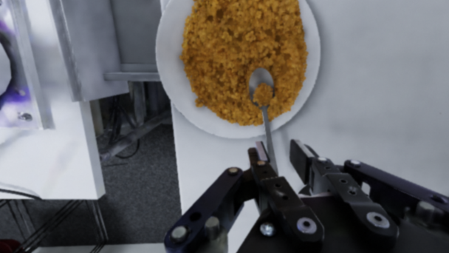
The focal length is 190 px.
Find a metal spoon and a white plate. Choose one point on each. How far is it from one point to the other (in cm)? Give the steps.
Metal spoon: at (266, 78), depth ≈ 22.7 cm
White plate: at (180, 34), depth ≈ 21.4 cm
Difference across the image ≈ 11.1 cm
Depth difference = 22.7 − 21.4 = 1.3 cm
Distance = √(difference across the image² + depth difference²) = √(11.1² + 1.3²) = 11.2 cm
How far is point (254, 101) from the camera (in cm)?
23.4
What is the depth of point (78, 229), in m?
1.359
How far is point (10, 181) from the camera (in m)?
0.417
